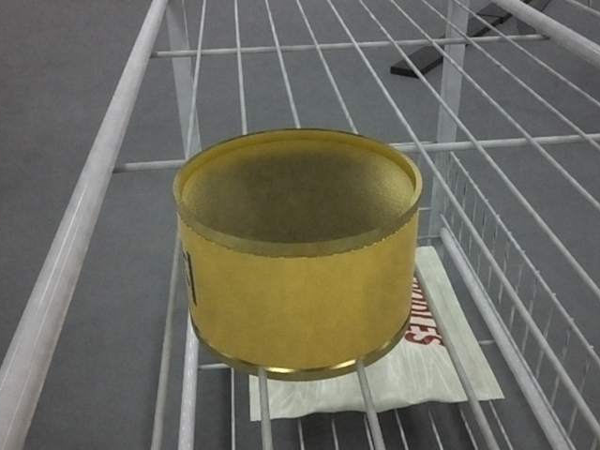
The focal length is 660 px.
Prompt: what's the real distance the yellow tin seen at (315, 300) to point (363, 38)
I need it in m. No need to be exact.
Response: 1.48

Prompt: How far is it from point (89, 67) over to point (460, 107)? I need it in m. No need to be exact.
Response: 0.78

Prompt: How far back from the lens is the yellow tin seen at (315, 300)? I need it in m. No need to be exact.
Response: 0.15

Prompt: Along the viewing direction, how far away is point (460, 107)? I need it in m. No need to be exact.
Response: 1.17

Prompt: I'd like the distance from the camera to point (89, 67). I need it in m. No need to be exact.
Response: 1.42

Prompt: Between point (269, 157) and point (525, 382), what's the distance? I need it in m. No need to be exact.
Response: 0.38

